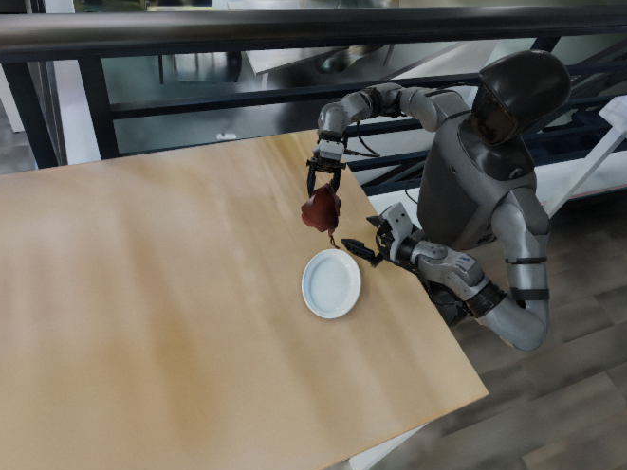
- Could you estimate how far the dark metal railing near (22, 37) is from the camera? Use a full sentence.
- The dark metal railing near (22, 37) sits 37.5 inches from the camera.
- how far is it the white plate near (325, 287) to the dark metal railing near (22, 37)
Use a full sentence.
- Going straight from the white plate near (325, 287) to the dark metal railing near (22, 37) covers 31.2 inches.
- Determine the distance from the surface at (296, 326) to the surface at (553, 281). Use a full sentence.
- The real-world distance between the surface at (296, 326) and the surface at (553, 281) is approximately 65.1 inches.
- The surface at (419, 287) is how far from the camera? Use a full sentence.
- The camera sees the surface at (419, 287) at a depth of 42.9 inches.
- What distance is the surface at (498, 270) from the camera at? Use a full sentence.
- In camera coordinates, the surface at (498, 270) has a depth of 85.2 inches.
